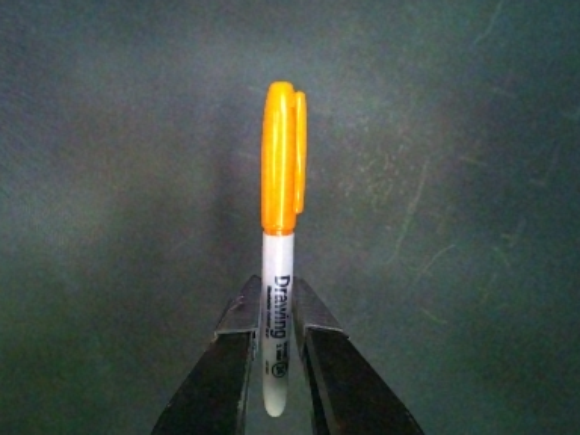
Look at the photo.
- How far sideways must you move the gripper to be aligned with the orange pen cap at pixel <286, 120>? (in mm) Tell me briefly.
- Something like 2 mm to the right.
- Project the fingertip-to-orange pen cap at pixel <286, 120> vector onto the approach axis: how long is it? (in mm) Answer in a sentence.
- That'd be 21 mm.
